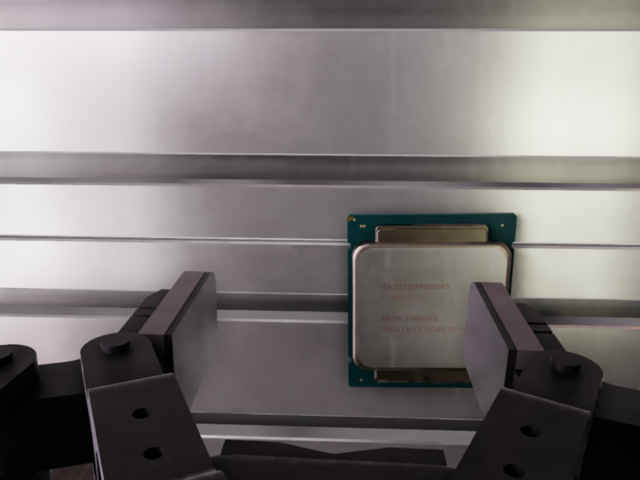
Prompt: What's the camera's distance to the surface at [146, 221]?
Response: approximately 174 mm

Prompt: Any idea how far the surface at [146, 221] is from the surface at [60, 133]?
Response: approximately 32 mm

Prompt: What's the straight distance from the surface at [308, 187] over to the surface at [87, 113]?
Response: approximately 62 mm

Prompt: Camera distance of the surface at [537, 271]?
Response: approximately 173 mm

